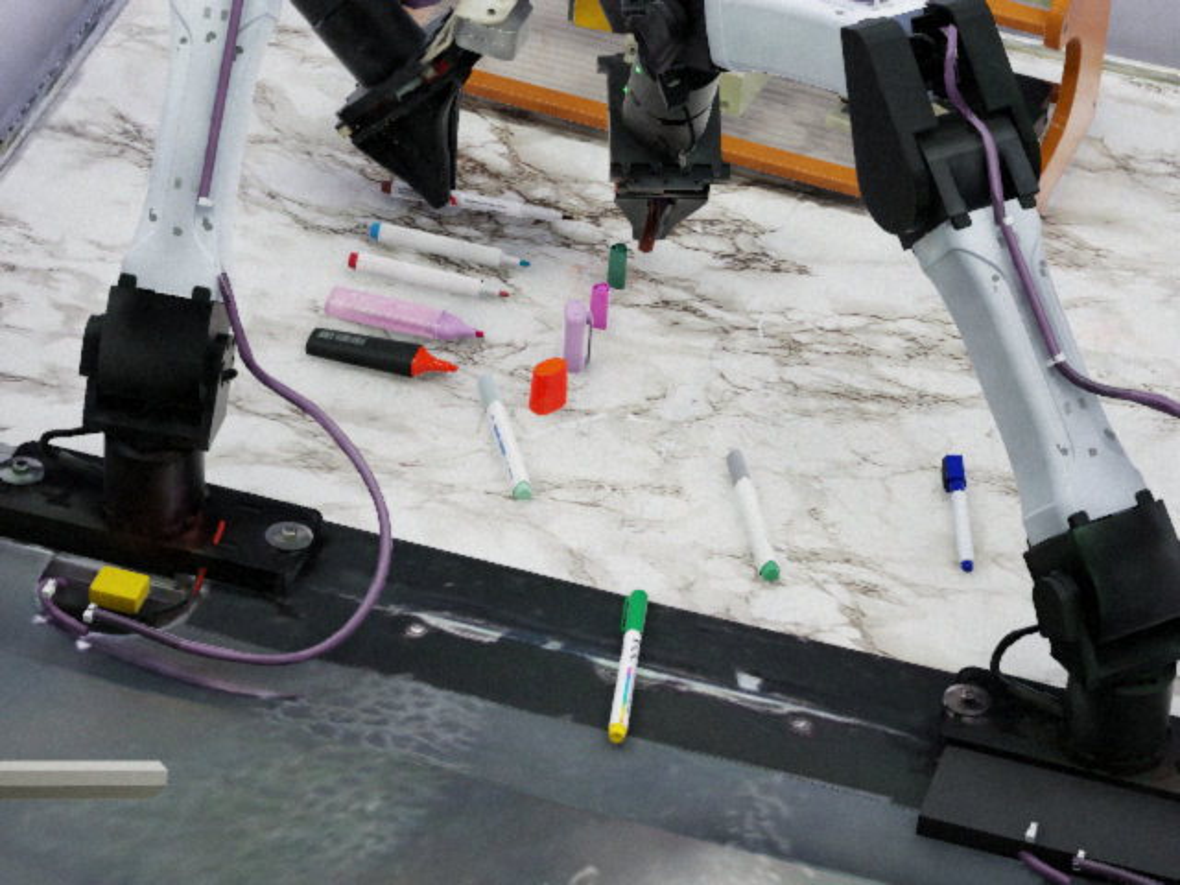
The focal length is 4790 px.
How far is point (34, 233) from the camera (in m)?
3.239
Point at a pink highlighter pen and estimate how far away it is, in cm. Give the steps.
Location: (364, 303)
Edge pixels: (326, 299), (482, 334)
Size in the image = sqrt((482 - 326)**2 + (334 - 299)**2) = 160 px
Physical size ~ 10.7 cm
Depth = focal length * physical size / size in the image = 4790 * 10.7 / 160 = 320.3 cm
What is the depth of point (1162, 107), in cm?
344.3
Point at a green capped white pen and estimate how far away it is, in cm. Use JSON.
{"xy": [629, 659], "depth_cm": 289.7}
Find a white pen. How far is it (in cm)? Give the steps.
Location: (417, 273)
Edge pixels: (348, 259), (508, 294)
Size in the image = sqrt((508 - 348)**2 + (294 - 259)**2) = 164 px
Physical size ~ 11.2 cm
Depth = focal length * physical size / size in the image = 4790 * 11.2 / 164 = 327.1 cm
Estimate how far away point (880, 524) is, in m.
3.036
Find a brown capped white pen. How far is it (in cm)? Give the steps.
Location: (524, 211)
Edge pixels: (451, 198), (575, 218)
Size in the image = sqrt((575 - 451)**2 + (218 - 198)**2) = 126 px
Physical size ~ 8.7 cm
Depth = focal length * physical size / size in the image = 4790 * 8.7 / 126 = 330.7 cm
